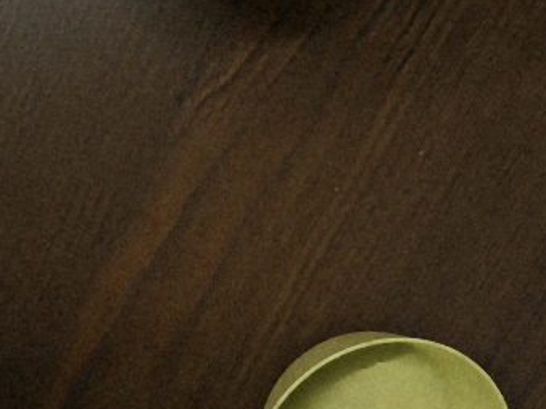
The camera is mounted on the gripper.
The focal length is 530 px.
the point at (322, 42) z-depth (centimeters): 24.5
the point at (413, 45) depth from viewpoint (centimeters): 25.1
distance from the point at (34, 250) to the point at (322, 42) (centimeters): 15.6
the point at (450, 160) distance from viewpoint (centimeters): 25.9
